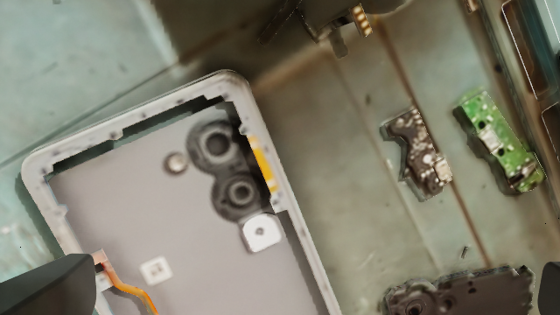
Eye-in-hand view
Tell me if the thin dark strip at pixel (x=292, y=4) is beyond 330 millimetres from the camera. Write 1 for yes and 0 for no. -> 0
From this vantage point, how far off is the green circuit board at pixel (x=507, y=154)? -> around 210 millimetres
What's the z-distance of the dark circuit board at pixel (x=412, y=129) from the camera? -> around 200 millimetres
